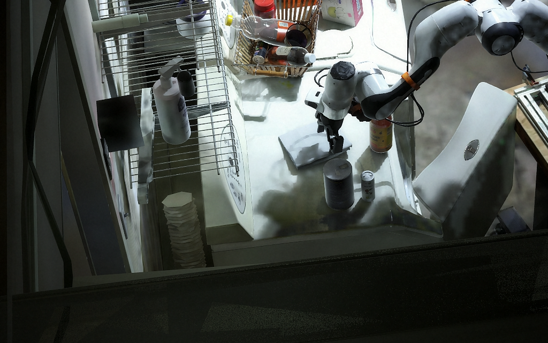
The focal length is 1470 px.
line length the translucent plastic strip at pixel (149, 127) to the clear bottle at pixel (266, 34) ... 2.4ft
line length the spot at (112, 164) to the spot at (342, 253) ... 2.8ft
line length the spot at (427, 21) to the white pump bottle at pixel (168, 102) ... 2.5ft
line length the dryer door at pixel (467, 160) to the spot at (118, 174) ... 3.7ft
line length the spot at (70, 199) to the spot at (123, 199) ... 1.6ft
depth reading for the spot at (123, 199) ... 13.2ft
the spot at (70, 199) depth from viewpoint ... 11.6ft
